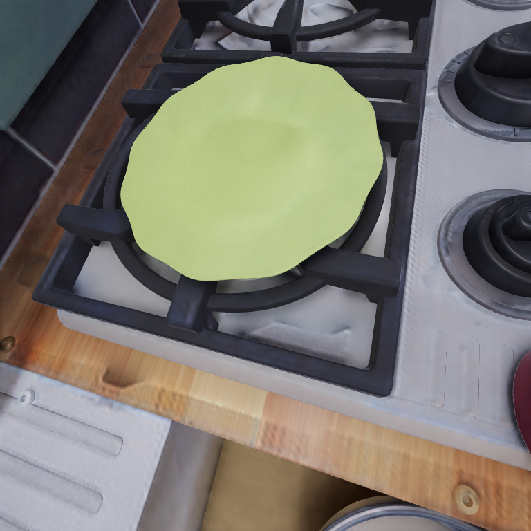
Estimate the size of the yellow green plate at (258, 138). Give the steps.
True size ≈ 9.4 cm
Edge pixels: (135, 241), (366, 99)
Apparent size = √((366 - 135)² + (241 - 99)²) = 271 px
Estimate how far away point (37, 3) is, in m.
0.117
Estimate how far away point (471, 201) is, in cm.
11.1
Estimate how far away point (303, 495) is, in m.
0.172
